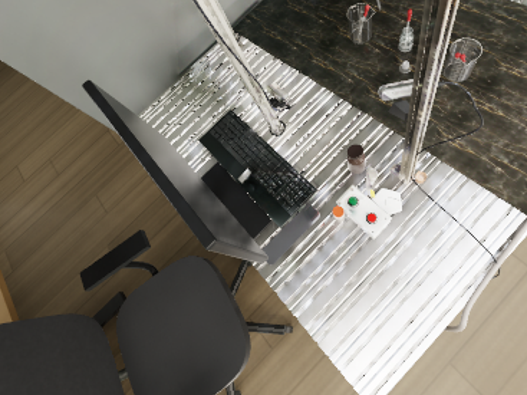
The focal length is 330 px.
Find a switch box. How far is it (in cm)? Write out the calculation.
Position in the image: (362, 211)
Endpoints: (344, 194), (383, 229)
Span in the image = √((383 - 344)² + (229 - 194)²) = 52 px
Actual span ≈ 13.5 cm
Depth = focal length · actual span / span in the image = 330 · 13.5 / 52 = 85.7 cm
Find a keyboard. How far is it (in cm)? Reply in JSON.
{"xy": [227, 148], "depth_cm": 111.3}
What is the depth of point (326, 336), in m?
0.849
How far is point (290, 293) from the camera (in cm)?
91.0
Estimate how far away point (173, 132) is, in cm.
122.3
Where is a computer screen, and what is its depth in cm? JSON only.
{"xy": [243, 221], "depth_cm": 101.4}
